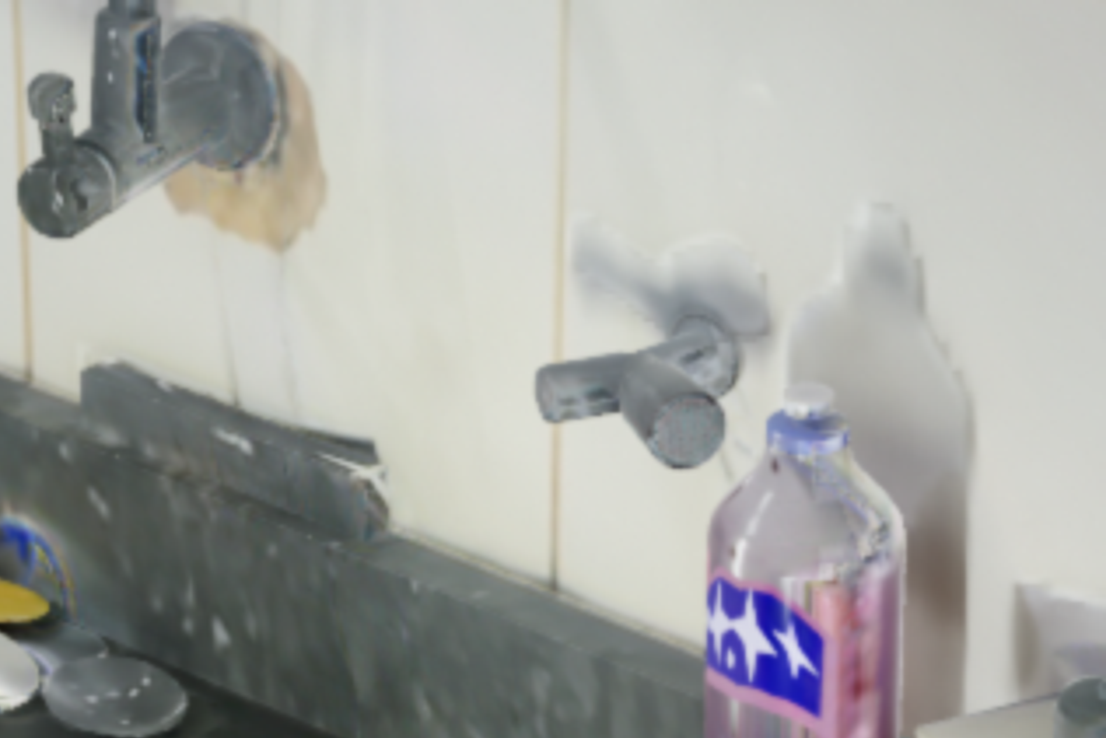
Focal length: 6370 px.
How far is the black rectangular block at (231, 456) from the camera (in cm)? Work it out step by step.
Physical size ≈ 2.8 cm
Endpoints: (221, 486), (248, 413)
Size in pixels = √((248 − 221)² + (486 − 413)²) = 78 px
Depth = focal length × physical size / size in pixels = 6370 × 2.8 / 78 = 228.7 cm
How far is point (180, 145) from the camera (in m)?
2.125
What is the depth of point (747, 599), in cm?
193.7
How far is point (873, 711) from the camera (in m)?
1.955
